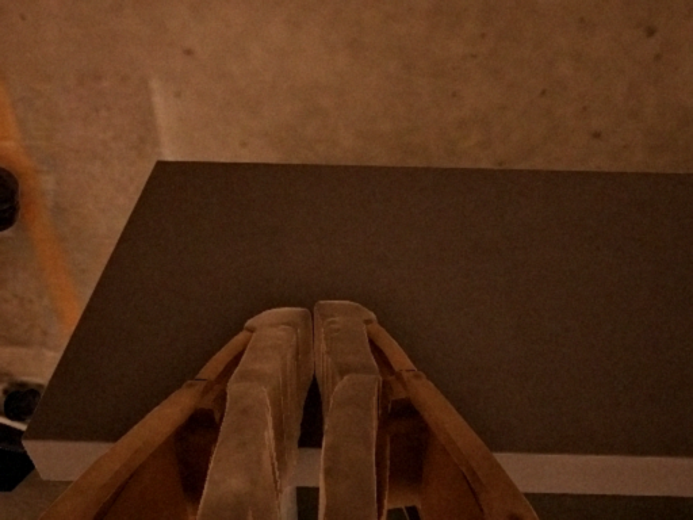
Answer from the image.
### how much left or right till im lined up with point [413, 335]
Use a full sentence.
Lining my fingers up with point [413, 335] takes a sideways move of 30 mm right.

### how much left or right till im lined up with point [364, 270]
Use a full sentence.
Lining my fingers up with point [364, 270] takes a sideways move of 16 mm right.

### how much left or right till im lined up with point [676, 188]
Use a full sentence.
Lining my fingers up with point [676, 188] takes a sideways move of 152 mm right.

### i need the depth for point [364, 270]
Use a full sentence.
The distance between the camera and point [364, 270] comes out to 206 mm.

